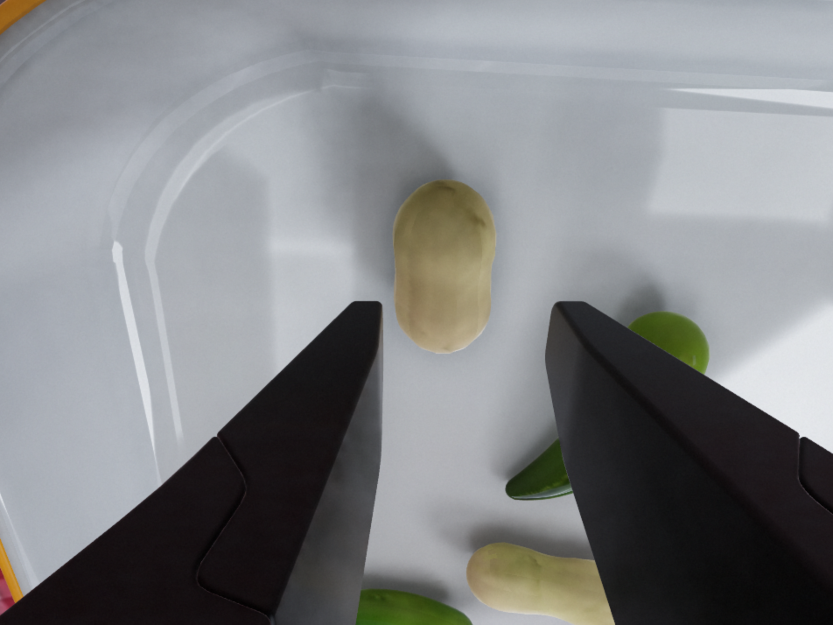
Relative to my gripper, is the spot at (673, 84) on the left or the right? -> Right for the spot at (673, 84).
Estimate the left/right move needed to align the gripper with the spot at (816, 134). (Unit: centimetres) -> Should be 6.0 centimetres to the right.
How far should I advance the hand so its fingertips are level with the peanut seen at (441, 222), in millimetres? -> That'd be 12 millimetres.
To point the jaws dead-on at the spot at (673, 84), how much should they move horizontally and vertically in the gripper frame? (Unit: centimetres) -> You'd move 3.4 centimetres to the right and 2.9 centimetres up.
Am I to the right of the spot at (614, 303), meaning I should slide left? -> no
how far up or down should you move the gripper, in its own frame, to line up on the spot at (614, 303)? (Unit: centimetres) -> For the arm to point straight at the spot at (614, 303), its up/down shift in the gripper frame is 1.2 centimetres down.
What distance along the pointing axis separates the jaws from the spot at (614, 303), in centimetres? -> 2.8 centimetres in the pointing direction.
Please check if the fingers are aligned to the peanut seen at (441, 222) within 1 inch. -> yes
